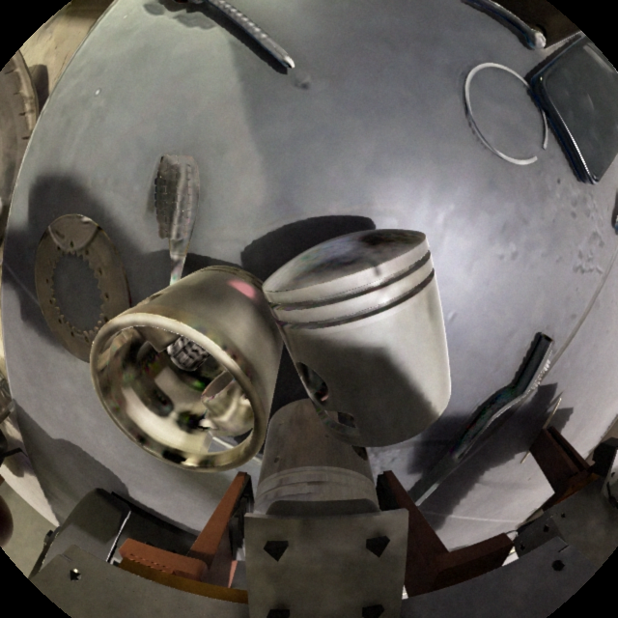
farther one between the point at (259, 304) and the clutch plate disc seen at (103, 261): the clutch plate disc seen at (103, 261)
farther one between the point at (48, 274) and the silver piston ring seen at (475, 70): the point at (48, 274)
farther one between the point at (205, 377) and the point at (292, 497): the point at (205, 377)
depth reading for the black mobile phone seen at (583, 179): 8.8 cm
the point at (305, 265) depth value: 7.3 cm
sensor-to-point at (169, 177) distance: 8.7 cm
estimated depth of the point at (424, 239): 6.9 cm
